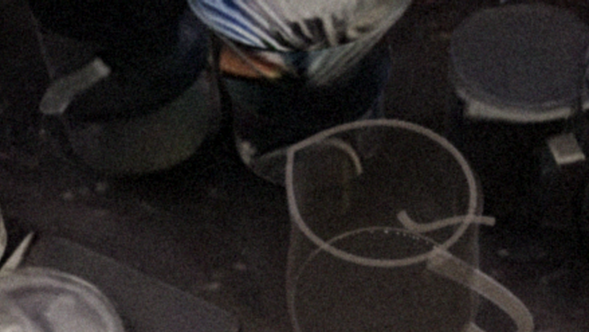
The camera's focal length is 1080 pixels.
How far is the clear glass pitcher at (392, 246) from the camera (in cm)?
54.5
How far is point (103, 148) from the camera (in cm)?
62.0
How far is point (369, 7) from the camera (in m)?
0.588
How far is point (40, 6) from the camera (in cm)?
56.5
